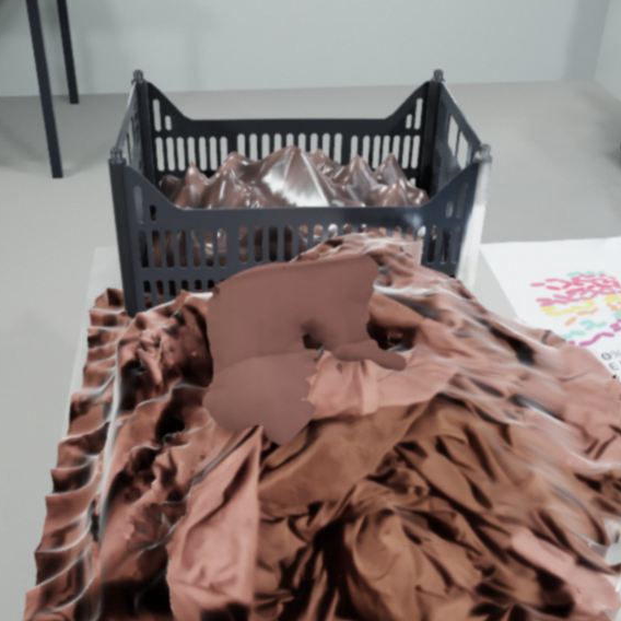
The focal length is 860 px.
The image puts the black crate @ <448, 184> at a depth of 97.0 cm.
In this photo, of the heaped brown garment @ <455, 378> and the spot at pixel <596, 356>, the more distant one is the spot at pixel <596, 356>.
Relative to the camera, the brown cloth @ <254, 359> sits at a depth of 64.4 cm.
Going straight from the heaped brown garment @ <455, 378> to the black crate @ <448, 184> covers 32.8 cm.
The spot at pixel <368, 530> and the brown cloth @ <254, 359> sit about 14.9 cm from each other.
